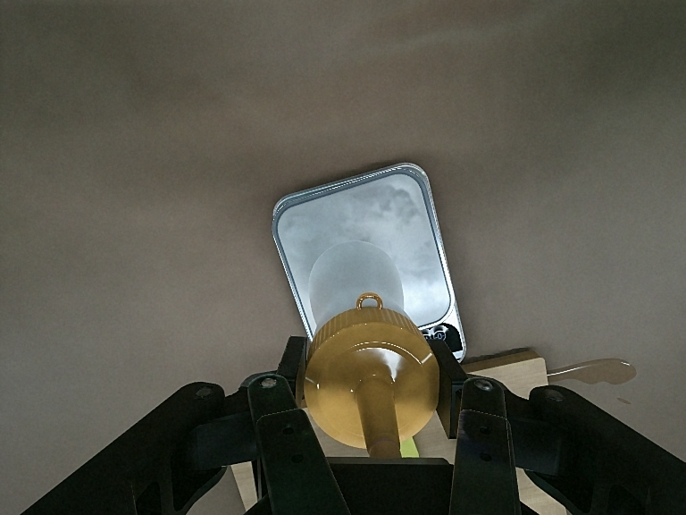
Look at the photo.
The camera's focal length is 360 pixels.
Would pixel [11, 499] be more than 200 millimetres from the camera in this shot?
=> yes
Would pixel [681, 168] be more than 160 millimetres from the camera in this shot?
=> yes
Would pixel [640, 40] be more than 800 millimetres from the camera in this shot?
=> no
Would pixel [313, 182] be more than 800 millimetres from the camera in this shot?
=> no
